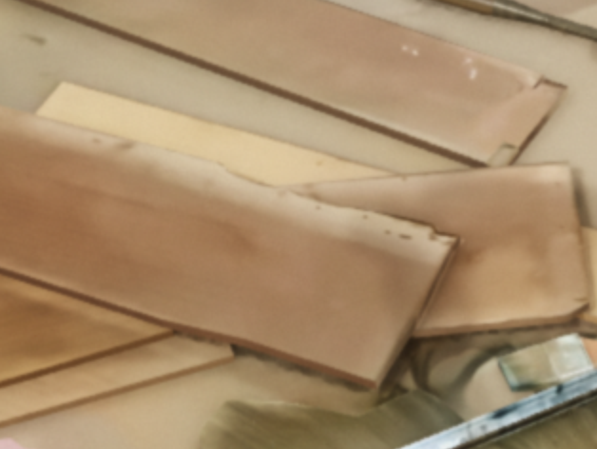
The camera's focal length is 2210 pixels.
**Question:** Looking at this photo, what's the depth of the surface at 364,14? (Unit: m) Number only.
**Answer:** 2.02

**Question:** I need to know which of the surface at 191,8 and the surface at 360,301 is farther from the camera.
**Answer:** surface at 191,8

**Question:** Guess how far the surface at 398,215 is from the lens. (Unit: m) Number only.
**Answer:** 1.82

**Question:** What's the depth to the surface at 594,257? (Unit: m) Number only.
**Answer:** 1.77

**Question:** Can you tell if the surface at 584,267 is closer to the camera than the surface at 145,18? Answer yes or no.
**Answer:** yes

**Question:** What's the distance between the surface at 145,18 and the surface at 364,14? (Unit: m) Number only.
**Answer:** 0.20

